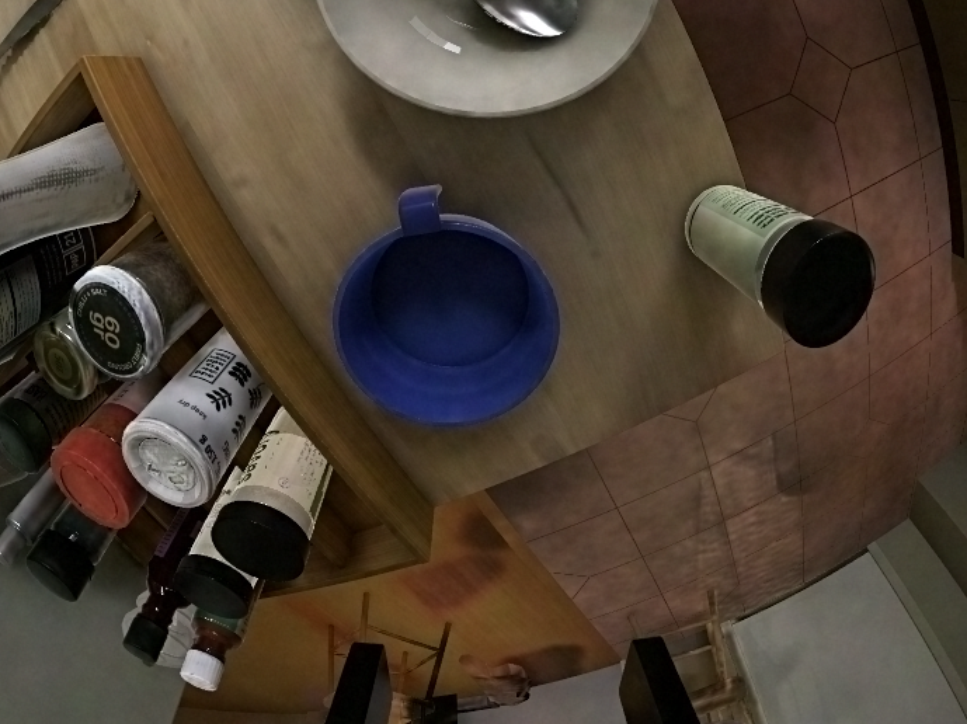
Does the spot at pixel (101,340) sit on the left-hand side of the gripper in this picture? -> Yes.
Give the up/down error between the gripper's forward axis and the white salt grinder @ (79,190), measured in the wrist camera view. Use inches. Positive means down. -> -5.1
Which direction and how far sideways to align the fingertips with the spice bottle @ (295,462)? Use inches. Count right as positive. -> -4.1
Gripper vs the blue container @ (484,334) in the camera picture: move up or move down to point straight at it? -> up
Estimate the left/right move needed to align the gripper with the white shaker can @ (215,414). Use inches. Count right as positive. -> -5.0
How far left/right must the TCP travel to sit in line with the white salt grinder @ (79,190)? Use inches. Use signs: + is right. -> -8.3
Please say if the spot at pixel (407,38) is on the left or right of the tool. -> left
With 17 inches more along my pointing direction, would I still be short of the blue container @ (484,334)? -> No.
